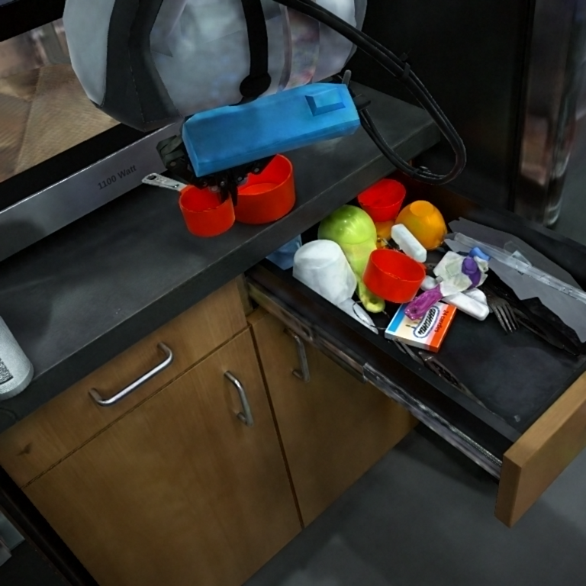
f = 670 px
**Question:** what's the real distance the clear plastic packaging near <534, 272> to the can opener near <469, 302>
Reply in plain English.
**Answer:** The vector from the clear plastic packaging near <534, 272> to the can opener near <469, 302> has a length of 8.4 centimeters.

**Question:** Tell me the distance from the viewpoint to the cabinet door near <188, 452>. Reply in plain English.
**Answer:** The distance from the camera to the cabinet door near <188, 452> is 94.8 centimeters.

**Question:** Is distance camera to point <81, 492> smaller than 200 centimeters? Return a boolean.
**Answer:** True

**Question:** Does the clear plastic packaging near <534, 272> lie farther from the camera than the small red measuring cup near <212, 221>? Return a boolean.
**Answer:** True

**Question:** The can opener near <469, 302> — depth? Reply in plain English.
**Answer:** The can opener near <469, 302> appears at a camera distance of 81.5 centimeters.

